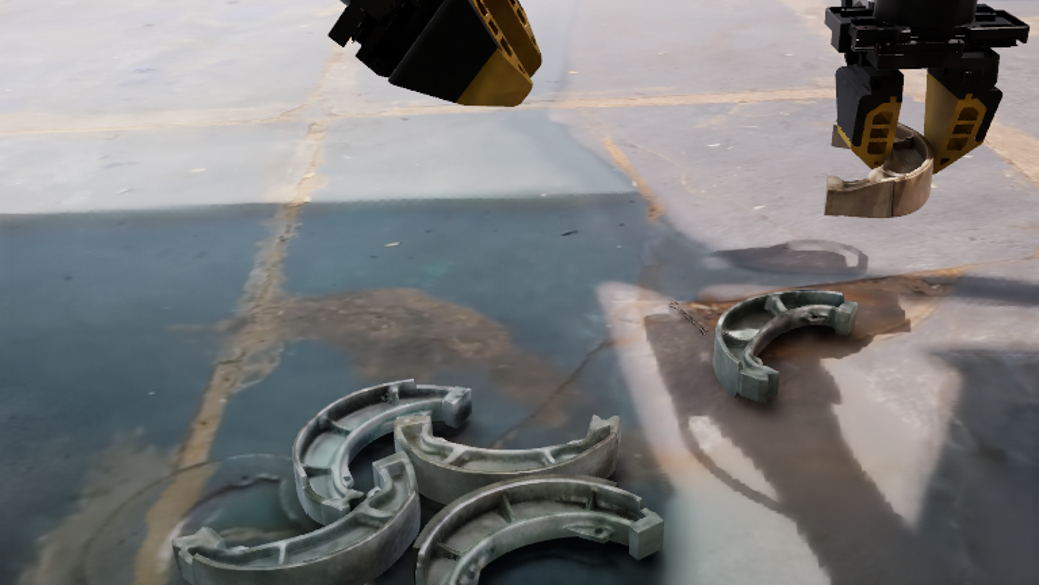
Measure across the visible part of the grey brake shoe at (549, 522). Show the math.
Actual size: about 11.3 cm
Edge pixels: (413, 543), (646, 508)
Size in pixels = sqrt((646 - 413)^2 + (543 - 508)^2) = 236 px
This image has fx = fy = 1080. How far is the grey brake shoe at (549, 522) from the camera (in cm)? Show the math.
Distance from the camera = focal length * actual size / size in pixels = 1080 * 11.3 / 236 = 51.7 cm
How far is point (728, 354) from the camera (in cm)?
64.2
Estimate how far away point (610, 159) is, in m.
1.016
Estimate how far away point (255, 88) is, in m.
1.258
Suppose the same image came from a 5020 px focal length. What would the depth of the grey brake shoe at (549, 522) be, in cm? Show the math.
Distance from the camera = focal length * actual size / size in pixels = 5020 * 11.3 / 236 = 240.4 cm
